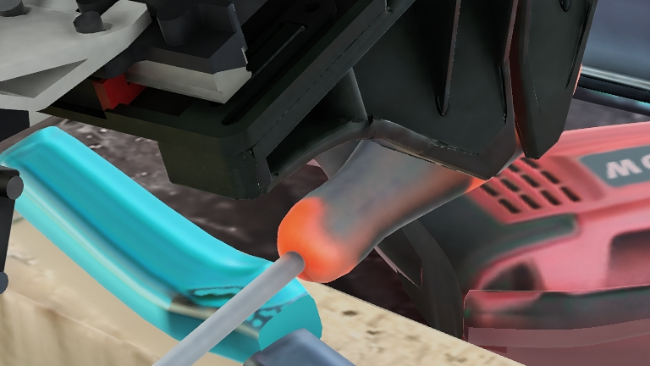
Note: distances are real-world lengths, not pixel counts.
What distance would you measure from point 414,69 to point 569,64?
86mm

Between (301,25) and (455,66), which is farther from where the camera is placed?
(455,66)

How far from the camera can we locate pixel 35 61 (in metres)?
0.402

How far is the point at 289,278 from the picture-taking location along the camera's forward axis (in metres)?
0.514

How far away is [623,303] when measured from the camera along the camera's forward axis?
0.650 meters

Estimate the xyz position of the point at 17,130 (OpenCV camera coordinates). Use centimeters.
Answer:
(-13.8, -2.4, 103.7)

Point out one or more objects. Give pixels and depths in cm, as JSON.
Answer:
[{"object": "orange grey screwdriver", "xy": [354, 221], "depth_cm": 52.0}]

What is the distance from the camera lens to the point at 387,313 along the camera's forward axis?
0.642 meters

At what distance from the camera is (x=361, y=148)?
538 mm

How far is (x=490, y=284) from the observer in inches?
25.80

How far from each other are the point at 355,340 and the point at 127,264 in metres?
0.065

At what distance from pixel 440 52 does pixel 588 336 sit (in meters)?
0.194

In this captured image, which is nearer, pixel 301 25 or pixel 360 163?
pixel 301 25

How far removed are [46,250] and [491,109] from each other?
0.202 metres

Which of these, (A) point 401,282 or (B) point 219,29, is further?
(A) point 401,282

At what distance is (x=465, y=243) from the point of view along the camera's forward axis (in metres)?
0.663

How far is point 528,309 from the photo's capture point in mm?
649

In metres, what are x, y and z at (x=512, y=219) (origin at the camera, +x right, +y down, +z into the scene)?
(0.054, 0.011, 0.664)
